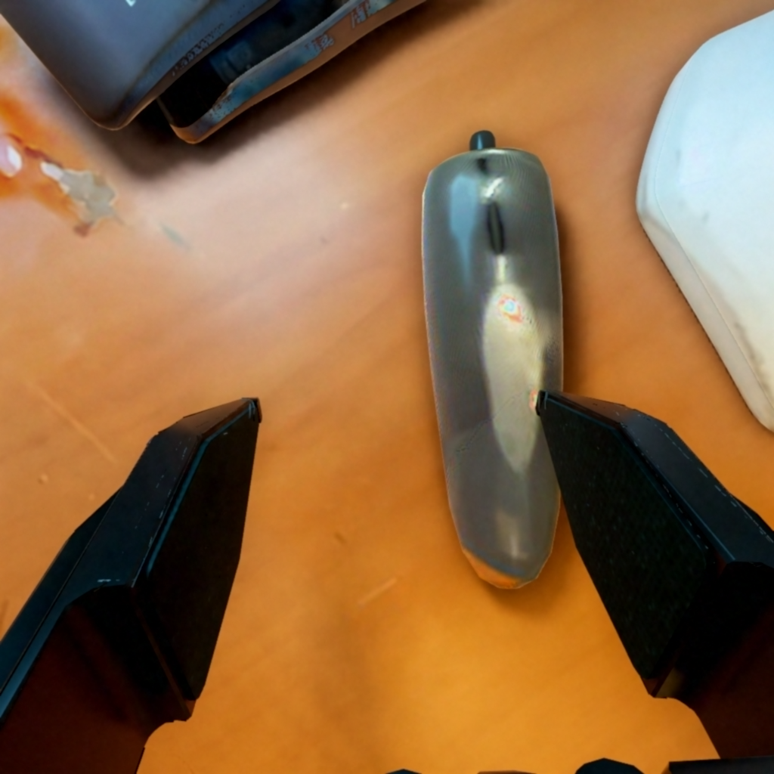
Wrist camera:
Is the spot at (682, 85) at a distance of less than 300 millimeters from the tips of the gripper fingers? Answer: yes
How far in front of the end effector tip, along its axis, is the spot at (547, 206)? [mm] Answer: around 46 millimeters
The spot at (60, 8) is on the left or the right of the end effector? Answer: left
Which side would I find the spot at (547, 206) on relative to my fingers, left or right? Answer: right
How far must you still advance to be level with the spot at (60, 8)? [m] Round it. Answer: around 0.07 meters
